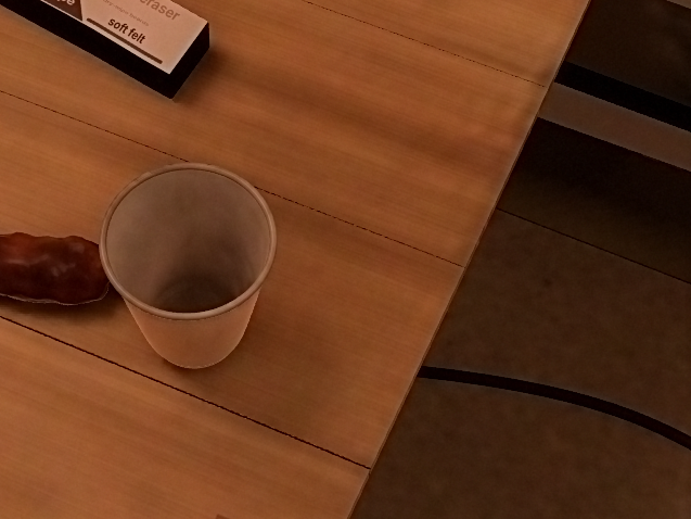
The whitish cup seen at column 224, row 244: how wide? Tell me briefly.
Looks like 0.10m.
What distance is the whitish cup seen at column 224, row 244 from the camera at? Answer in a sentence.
The depth is 1.21m.
